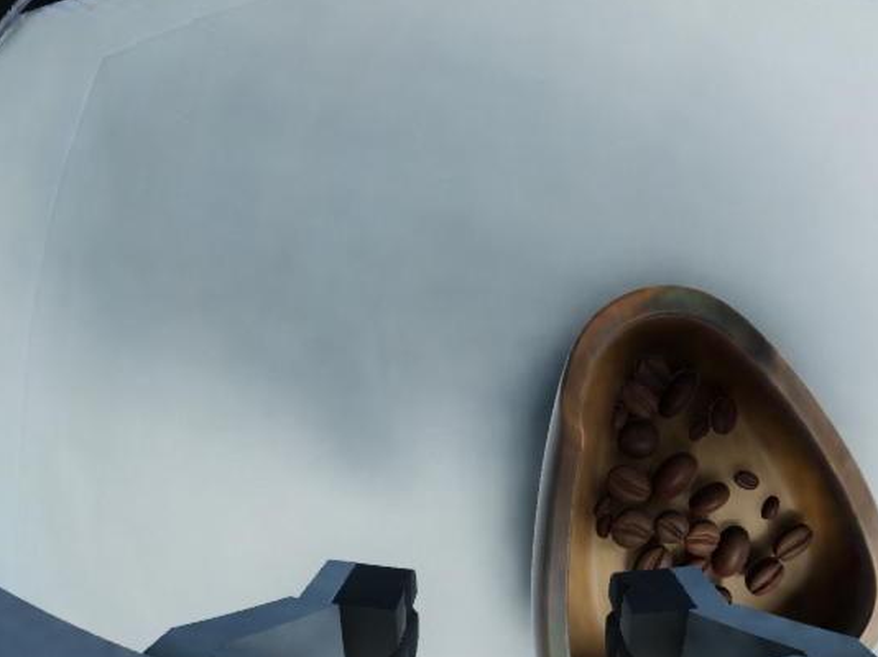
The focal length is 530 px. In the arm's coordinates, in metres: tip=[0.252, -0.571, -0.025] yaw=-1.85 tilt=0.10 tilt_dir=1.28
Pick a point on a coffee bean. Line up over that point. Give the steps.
Coffee bean: at (722, 557)
Where the gripper would land: (525, 542)
Offset right in the picture ~ 0.041 m
Offset up in the picture ~ 0.000 m
Picture right, in the arm's axes = (cos(yaw), sin(yaw)) = (cos(-1.85), sin(-1.85)) = (-0.276, -0.961)
Picture up, in the arm's axes = (-sin(yaw), cos(yaw)) = (0.961, -0.276)
Move = offset right * picture right + offset up * picture up = 0.041 * (-0.276, -0.961) + 0.000 * (0.961, -0.276) = (-0.011, -0.039) m
Goal = tip + move = (0.252, -0.571) + (-0.011, -0.039) = (0.241, -0.610) m
Length of the move = sqrt((-0.011)**2 + (-0.039)**2) = 0.041 m
Lined up to begin with (within 0.02 m)? 0.041 >= 0.02, so no
